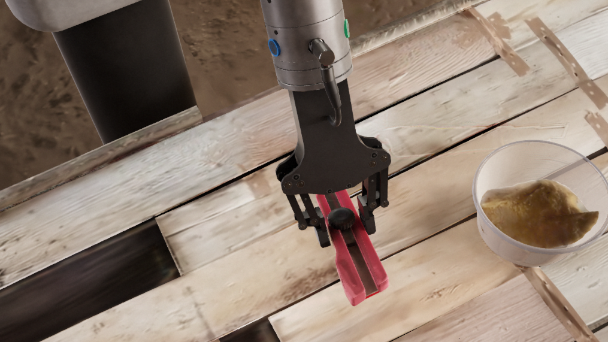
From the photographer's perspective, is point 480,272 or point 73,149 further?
point 73,149

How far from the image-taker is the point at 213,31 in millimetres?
2062

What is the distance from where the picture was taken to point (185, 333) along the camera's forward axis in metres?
0.675

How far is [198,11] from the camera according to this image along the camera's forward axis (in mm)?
2108

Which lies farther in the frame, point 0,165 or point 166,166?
point 0,165

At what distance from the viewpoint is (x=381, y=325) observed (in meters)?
0.667

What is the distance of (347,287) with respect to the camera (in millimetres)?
593

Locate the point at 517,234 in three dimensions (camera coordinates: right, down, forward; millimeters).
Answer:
(188, 56, 674)

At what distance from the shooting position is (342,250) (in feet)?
2.046

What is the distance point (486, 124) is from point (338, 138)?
255mm

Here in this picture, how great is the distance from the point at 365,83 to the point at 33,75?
1422 millimetres

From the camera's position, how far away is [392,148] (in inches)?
30.45

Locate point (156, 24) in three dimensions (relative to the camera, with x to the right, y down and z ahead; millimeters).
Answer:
(-155, -154, 802)

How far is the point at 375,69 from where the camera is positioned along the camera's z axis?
0.830 metres

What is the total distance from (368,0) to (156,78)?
4.372ft

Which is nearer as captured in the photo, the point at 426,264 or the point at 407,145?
the point at 426,264

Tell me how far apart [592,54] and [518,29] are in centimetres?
8.3
